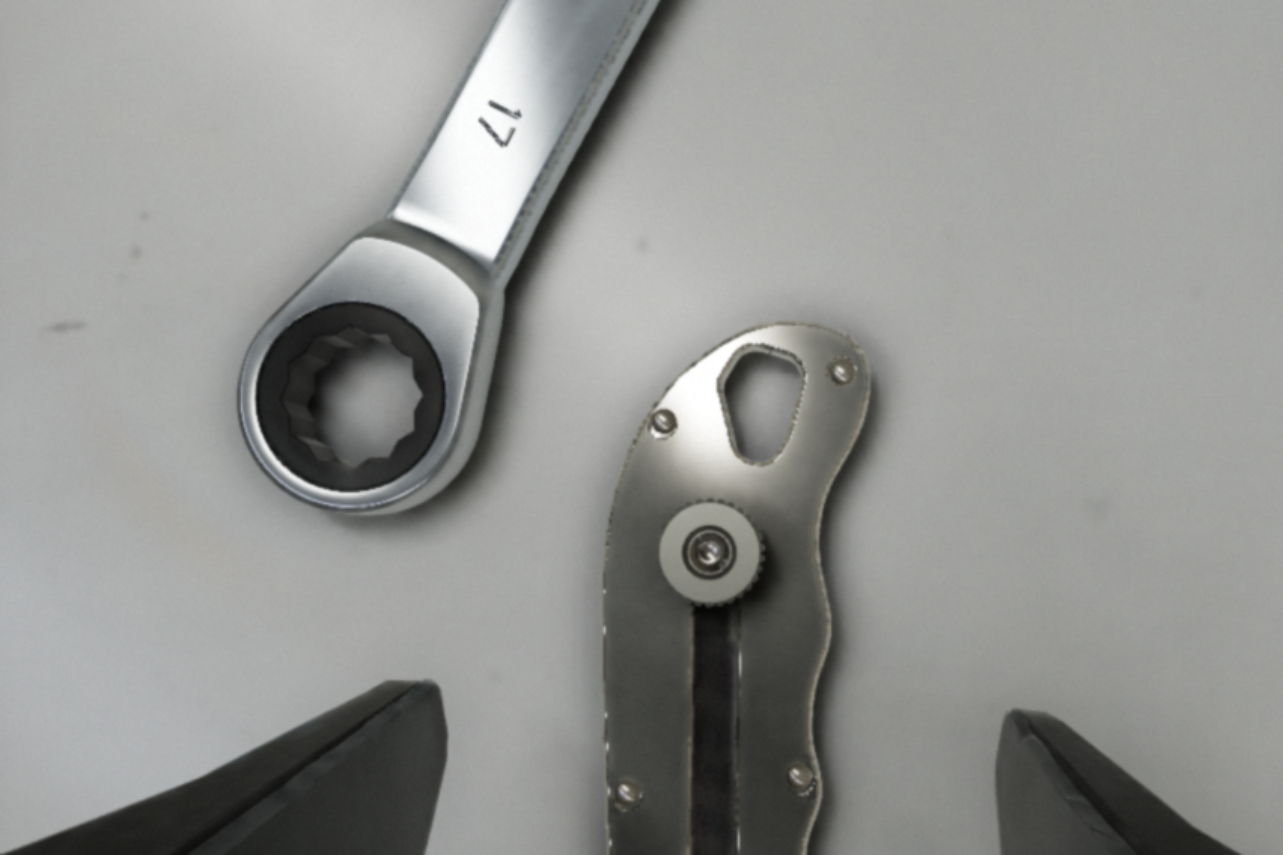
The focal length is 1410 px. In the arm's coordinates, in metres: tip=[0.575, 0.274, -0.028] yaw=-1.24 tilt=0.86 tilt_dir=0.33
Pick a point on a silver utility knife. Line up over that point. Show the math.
Silver utility knife: at (703, 762)
Spot straight below the gripper: (738, 643)
Gap right in the picture ≈ -0.004 m
Gap up in the picture ≈ -0.017 m
Picture right, in the arm's axes = (cos(yaw), sin(yaw)) = (cos(-1.24), sin(-1.24)) = (0.325, -0.946)
Picture up, in the arm's axes = (-sin(yaw), cos(yaw)) = (0.946, 0.325)
Move = gap right · picture right + gap up · picture up = -0.004 · (0.325, -0.946) + (-0.017) · (0.946, 0.325) = (-0.017, -0.002) m
New position = tip + move = (0.575, 0.274) + (-0.017, -0.002) = (0.558, 0.272) m
Length of the move = √((-0.017)² + (-0.002)²) = 0.017 m
Lined up to begin with (within 0.02 m)? 0.017 < 0.02, so yes
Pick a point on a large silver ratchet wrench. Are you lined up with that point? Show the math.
Large silver ratchet wrench: at (538, 63)
Spot straight below the gripper: (738, 643)
Gap right in the picture ≈ -0.031 m
Gap up in the picture ≈ 0.079 m
Picture right, in the arm's axes = (cos(yaw), sin(yaw)) = (cos(-1.24), sin(-1.24)) = (0.325, -0.946)
Picture up, in the arm's axes = (-sin(yaw), cos(yaw)) = (0.946, 0.325)
Move = gap right · picture right + gap up · picture up = -0.031 · (0.325, -0.946) + 0.079 · (0.946, 0.325) = (0.065, 0.055) m
New position = tip + move = (0.575, 0.274) + (0.065, 0.055) = (0.640, 0.329) m
Length of the move = √(0.065² + 0.055²) = 0.085 m
Lined up (within 0.02 m)? 0.085 ≥ 0.02, so no
